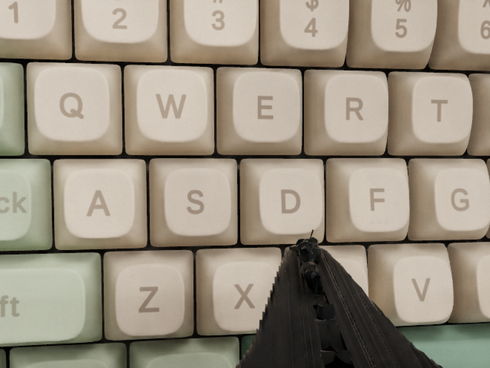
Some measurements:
Along where the gripper points, the separation between its tips and point column 482, row 183 is 3.7 centimeters.
In the gripper's forward direction, the gap from the tips to point column 480, row 10 measures 5.6 centimeters.
From the hand's current position, point column 482, row 183 is to the right.
Relative to my fingers, point column 480, row 10 is on my right.
